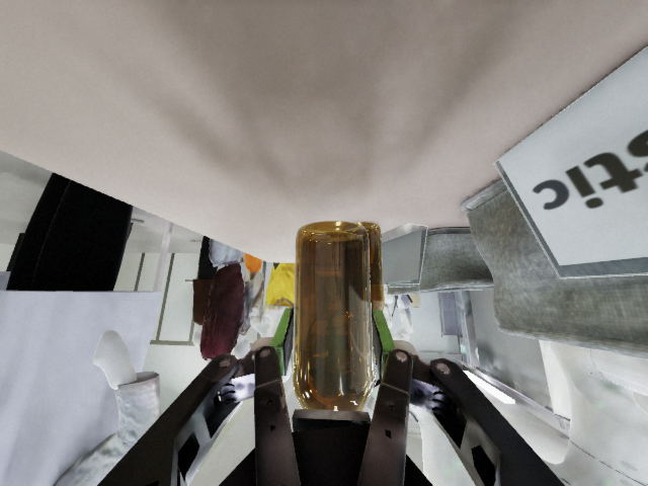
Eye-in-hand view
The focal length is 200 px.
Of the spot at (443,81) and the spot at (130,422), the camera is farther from the spot at (130,422).
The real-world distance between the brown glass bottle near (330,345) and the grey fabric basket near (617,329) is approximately 5.5 inches.
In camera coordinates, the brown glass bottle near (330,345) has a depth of 4.4 inches.
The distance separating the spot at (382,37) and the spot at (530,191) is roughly 4.7 inches.
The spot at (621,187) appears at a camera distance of 3.4 inches.
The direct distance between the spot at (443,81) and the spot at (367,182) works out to 3.3 inches.
